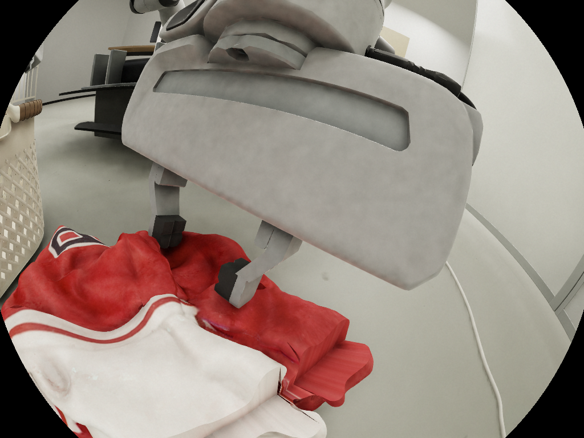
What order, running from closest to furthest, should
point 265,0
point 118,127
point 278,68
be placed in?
point 265,0 → point 278,68 → point 118,127

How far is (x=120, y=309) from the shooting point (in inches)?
2.51

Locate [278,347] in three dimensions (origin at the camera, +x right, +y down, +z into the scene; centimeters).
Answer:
(-0.6, 5.6, 7.9)

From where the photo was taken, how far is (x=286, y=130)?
68 millimetres

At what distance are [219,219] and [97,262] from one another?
0.199m

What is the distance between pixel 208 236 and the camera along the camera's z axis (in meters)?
0.124

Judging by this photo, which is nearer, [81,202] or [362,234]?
[362,234]

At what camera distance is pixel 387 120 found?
60mm

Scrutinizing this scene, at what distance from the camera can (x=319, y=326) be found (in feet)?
0.315

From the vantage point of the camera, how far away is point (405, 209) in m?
0.057

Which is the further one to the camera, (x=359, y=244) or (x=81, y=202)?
(x=81, y=202)

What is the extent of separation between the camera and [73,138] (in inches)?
15.11

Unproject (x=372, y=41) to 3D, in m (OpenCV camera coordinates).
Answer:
(0.039, -0.085, 0.070)

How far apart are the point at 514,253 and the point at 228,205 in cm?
70.3

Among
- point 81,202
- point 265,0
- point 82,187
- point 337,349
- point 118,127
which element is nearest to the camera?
point 265,0

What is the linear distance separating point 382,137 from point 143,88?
14.6 cm

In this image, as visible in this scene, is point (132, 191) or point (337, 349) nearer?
point (337, 349)

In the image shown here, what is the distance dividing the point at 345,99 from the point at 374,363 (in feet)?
0.638

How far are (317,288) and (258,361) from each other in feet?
0.505

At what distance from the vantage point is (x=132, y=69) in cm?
31.4

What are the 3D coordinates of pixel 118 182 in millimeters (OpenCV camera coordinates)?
(-294, -63, 270)

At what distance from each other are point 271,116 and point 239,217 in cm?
22.9

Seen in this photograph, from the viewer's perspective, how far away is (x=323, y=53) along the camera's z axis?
0.204 ft
